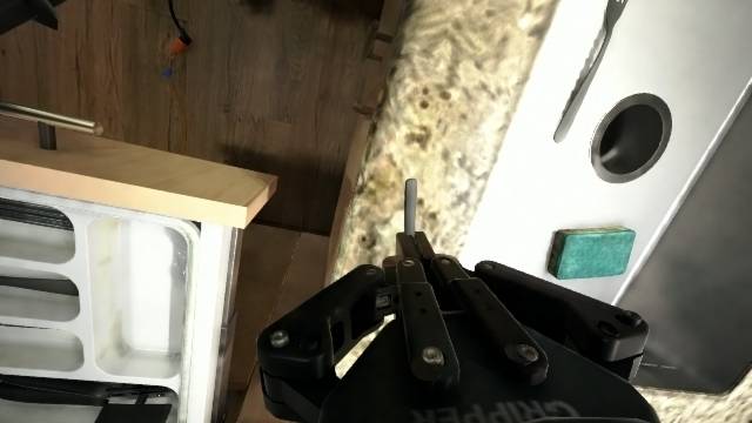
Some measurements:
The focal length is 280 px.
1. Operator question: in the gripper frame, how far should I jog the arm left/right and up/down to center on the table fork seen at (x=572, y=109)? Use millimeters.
right by 226 and up by 87
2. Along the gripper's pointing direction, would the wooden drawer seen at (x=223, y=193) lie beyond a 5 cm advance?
Yes.
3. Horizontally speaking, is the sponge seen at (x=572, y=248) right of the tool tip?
Yes.
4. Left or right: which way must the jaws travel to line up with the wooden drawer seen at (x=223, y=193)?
left
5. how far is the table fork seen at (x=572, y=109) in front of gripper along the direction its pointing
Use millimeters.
176
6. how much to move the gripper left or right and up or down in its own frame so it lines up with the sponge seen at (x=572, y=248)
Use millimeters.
right by 261 and down by 91
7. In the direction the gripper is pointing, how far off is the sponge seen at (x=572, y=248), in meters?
0.167
